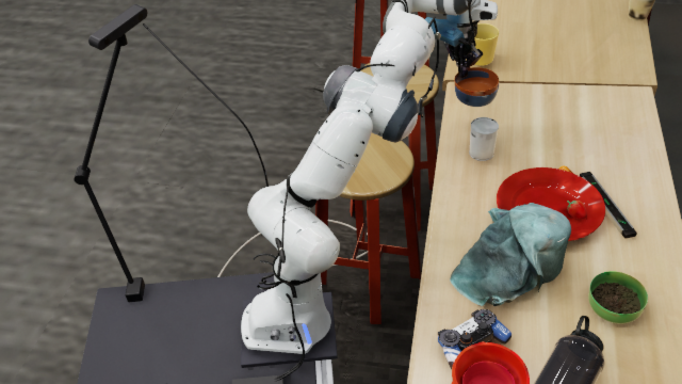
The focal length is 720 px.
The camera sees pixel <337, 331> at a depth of 2.72 m.
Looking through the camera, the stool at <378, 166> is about 2.42 m away.
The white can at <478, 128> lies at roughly 1.90 m from the camera.
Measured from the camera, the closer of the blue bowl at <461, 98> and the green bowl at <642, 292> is the green bowl.
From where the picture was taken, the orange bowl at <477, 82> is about 2.00 m away.
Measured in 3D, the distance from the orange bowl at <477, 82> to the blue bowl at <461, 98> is 0.10 m.
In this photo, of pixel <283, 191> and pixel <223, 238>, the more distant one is pixel <223, 238>.
